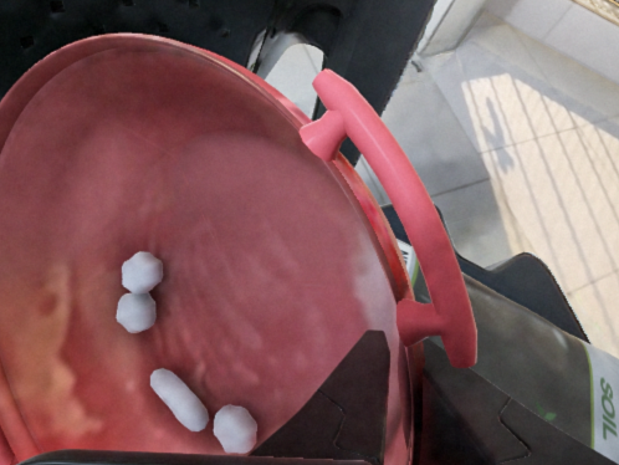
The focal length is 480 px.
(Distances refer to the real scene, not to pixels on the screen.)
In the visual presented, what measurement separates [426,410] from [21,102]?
0.121m

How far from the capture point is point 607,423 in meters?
0.425

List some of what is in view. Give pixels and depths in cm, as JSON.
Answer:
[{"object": "long white pebble", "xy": [172, 386], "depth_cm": 16.3}]

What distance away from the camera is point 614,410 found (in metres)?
0.443

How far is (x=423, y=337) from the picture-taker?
77mm

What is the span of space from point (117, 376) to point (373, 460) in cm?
14.1

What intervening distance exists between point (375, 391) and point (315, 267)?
0.213ft

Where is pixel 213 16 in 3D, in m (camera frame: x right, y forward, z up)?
(-0.076, 0.383, 0.171)

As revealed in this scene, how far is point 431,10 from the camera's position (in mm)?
367

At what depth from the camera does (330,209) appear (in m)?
0.131

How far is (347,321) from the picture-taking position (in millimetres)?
135

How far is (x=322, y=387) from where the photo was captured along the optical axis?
7.5cm

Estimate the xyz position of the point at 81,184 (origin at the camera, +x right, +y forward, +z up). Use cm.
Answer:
(-7.2, 15.7, 1.5)

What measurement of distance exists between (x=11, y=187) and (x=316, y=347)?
3.96 inches

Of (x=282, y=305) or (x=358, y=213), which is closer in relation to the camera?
(x=358, y=213)

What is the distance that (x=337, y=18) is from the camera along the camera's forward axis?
1.389 feet

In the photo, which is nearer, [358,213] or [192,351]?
[358,213]

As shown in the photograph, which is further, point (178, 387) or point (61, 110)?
point (178, 387)
